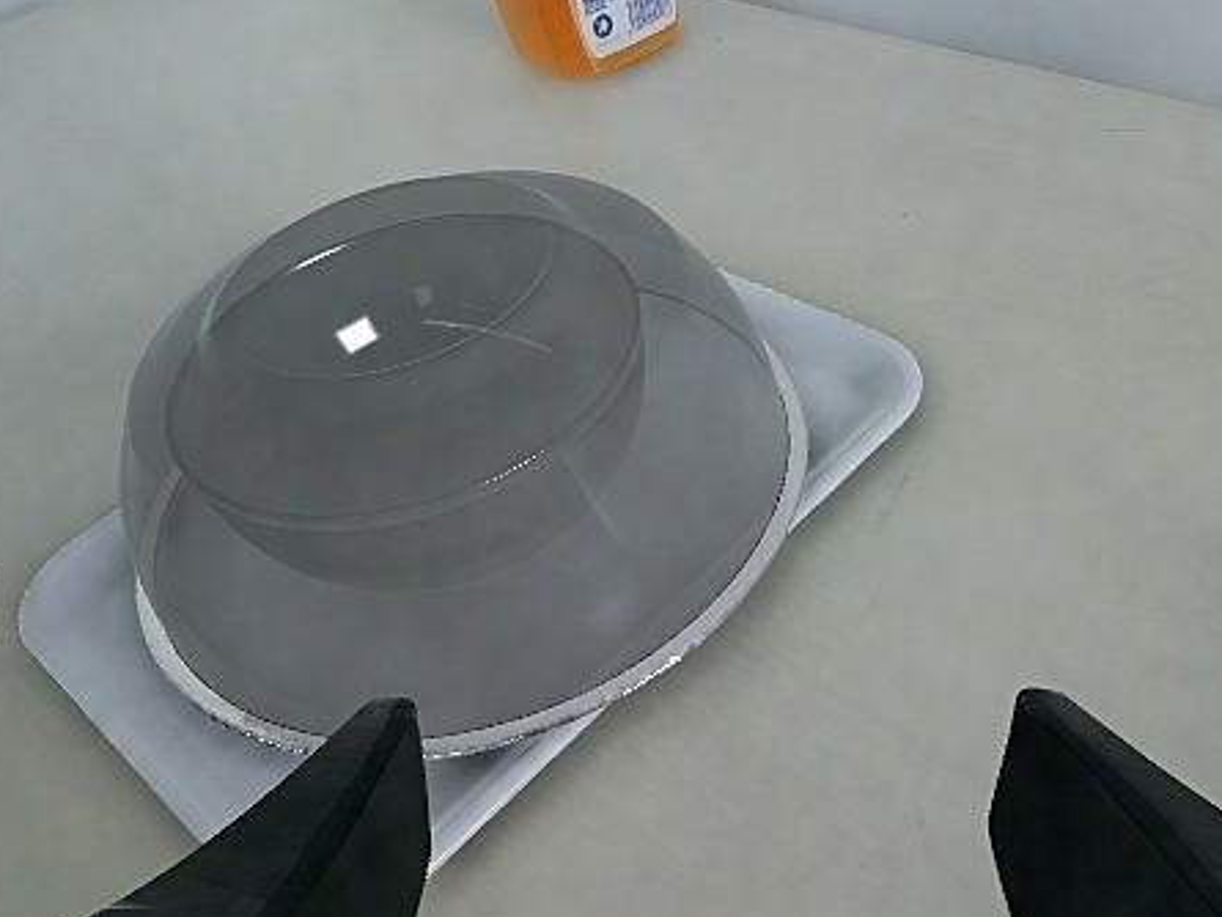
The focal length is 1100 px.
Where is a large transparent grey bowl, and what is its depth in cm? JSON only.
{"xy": [490, 536], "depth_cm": 26.4}
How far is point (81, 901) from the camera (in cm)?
28.8
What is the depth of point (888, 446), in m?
0.362
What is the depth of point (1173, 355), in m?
0.373
